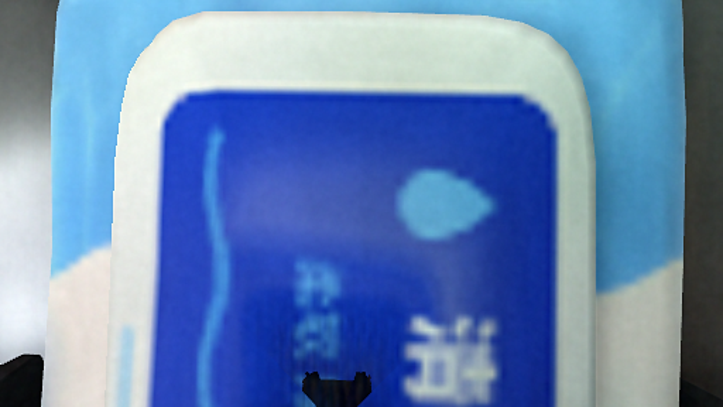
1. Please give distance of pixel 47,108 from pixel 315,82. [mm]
61 mm
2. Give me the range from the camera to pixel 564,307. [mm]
79 mm
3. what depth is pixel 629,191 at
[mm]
84 mm
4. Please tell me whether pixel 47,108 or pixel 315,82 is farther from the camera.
pixel 47,108
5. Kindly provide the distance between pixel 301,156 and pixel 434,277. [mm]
22 mm
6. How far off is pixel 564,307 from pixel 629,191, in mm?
19 mm
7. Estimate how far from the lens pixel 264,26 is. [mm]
79 mm
